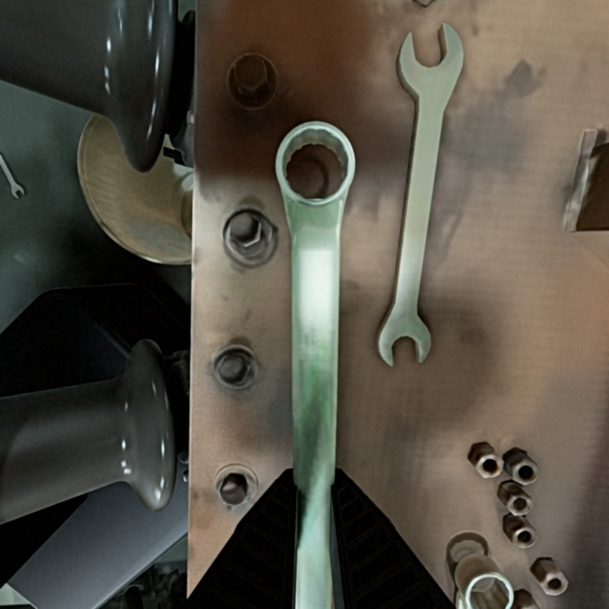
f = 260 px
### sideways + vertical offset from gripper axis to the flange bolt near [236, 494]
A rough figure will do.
4 cm left and 5 cm down

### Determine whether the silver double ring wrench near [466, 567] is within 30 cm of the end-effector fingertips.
yes

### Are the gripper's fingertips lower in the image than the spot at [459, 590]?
no

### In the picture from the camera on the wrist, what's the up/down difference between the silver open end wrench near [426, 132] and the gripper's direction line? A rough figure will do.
14 cm up

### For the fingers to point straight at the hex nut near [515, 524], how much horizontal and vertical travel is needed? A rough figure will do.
12 cm right and 7 cm down

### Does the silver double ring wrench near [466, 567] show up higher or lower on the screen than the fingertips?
lower

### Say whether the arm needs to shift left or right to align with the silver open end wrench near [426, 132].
right

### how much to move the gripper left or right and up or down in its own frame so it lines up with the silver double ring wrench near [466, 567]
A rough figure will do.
9 cm right and 9 cm down

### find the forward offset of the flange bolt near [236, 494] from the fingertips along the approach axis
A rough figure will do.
4 cm

